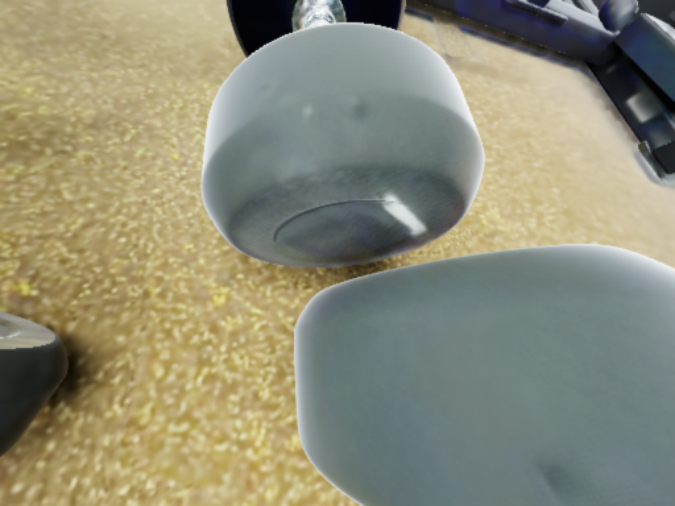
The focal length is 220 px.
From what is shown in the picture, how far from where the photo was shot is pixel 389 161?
0.239 ft

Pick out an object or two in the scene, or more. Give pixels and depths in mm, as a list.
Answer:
- black dumbbell [398, 170]: 76 mm

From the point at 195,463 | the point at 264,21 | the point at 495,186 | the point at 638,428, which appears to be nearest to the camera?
the point at 638,428

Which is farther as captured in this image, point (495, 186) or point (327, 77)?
point (495, 186)

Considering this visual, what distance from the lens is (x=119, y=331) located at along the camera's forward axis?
0.149m

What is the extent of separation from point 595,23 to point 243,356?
35.66 inches

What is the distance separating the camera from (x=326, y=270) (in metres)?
0.203

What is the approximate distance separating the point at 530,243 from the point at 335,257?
28.5cm

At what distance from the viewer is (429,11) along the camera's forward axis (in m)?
0.426

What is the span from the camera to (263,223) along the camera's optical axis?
0.335 feet

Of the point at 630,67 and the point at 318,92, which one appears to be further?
the point at 630,67

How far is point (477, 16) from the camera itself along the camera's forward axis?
0.415 m

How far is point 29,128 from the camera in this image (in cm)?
17.3

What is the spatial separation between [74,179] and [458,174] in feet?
0.866

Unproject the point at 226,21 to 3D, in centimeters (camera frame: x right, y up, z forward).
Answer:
(-13.5, 28.0, 26.8)

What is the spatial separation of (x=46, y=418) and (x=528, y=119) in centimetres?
66.9

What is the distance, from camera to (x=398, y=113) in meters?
0.069

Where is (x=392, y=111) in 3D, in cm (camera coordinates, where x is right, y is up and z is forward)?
(1.7, 4.4, 6.8)
